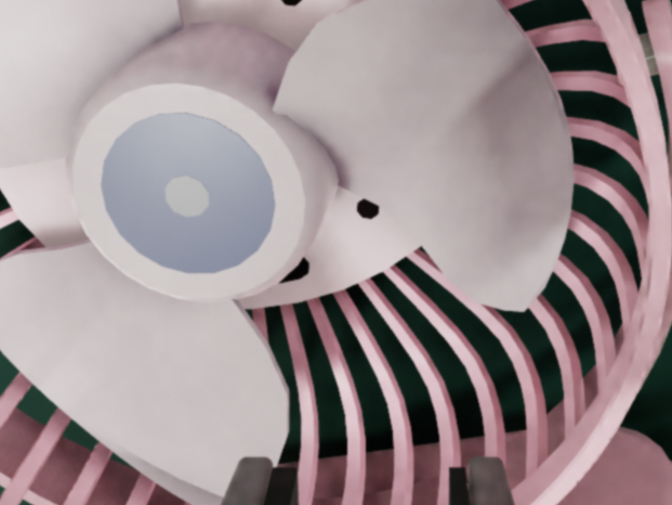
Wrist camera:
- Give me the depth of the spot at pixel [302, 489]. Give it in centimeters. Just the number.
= 26.6
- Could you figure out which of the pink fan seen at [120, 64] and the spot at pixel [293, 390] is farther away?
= spot at pixel [293, 390]
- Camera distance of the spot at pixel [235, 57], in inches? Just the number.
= 8.5
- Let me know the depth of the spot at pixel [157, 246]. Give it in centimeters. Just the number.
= 22.5
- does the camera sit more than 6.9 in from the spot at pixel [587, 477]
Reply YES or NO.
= YES
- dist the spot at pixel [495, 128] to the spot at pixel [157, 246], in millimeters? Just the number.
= 60
